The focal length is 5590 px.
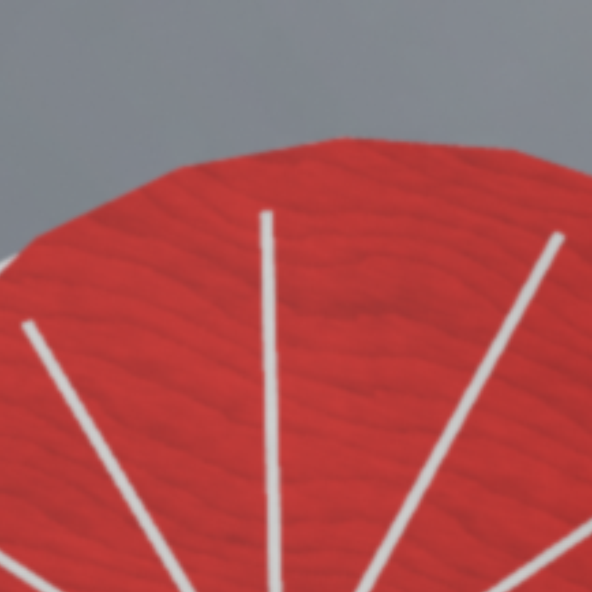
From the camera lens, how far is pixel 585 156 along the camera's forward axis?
2013 millimetres

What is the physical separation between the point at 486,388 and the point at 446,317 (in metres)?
0.017

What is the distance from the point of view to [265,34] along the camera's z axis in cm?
205.0

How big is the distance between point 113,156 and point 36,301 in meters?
1.073

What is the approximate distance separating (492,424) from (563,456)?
13 mm

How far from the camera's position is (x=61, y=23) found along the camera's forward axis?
2052mm

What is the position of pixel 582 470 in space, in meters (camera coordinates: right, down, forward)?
(0.047, 0.029, 0.916)

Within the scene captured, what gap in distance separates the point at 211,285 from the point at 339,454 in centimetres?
4.2

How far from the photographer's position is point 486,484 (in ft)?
2.999

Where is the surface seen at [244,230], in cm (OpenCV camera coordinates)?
(-0.9, -1.1, 94.9)

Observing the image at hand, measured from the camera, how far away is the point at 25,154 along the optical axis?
2.010 m

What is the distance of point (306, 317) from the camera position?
3.073 ft

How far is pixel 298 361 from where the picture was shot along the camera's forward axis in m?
0.930

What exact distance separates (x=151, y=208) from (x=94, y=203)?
1.045 m

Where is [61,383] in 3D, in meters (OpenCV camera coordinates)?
(-0.039, 0.014, 0.926)

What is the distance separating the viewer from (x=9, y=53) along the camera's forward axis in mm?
2042

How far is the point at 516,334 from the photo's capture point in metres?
0.935
